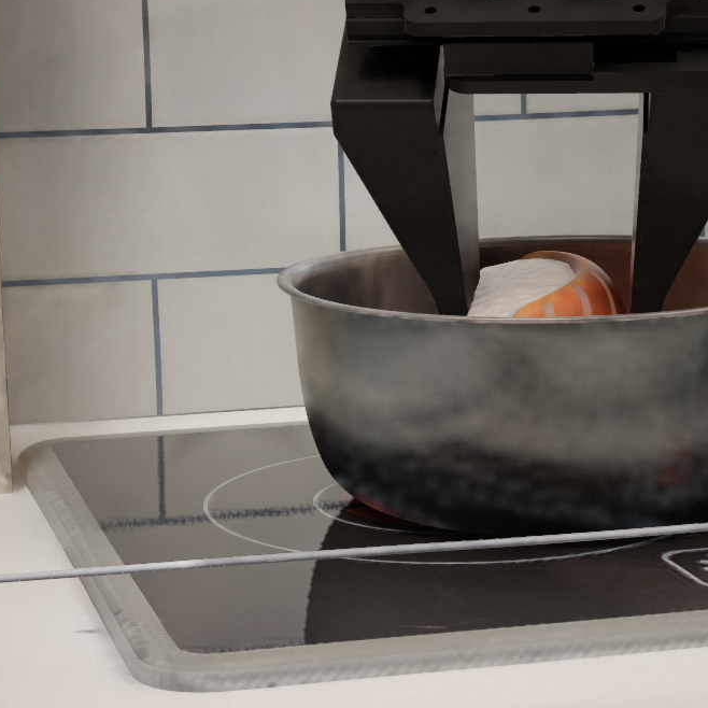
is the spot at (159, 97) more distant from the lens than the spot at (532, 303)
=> yes
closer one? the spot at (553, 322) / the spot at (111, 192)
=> That's the spot at (553, 322).
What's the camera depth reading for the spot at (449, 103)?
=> Depth: 52.9cm.
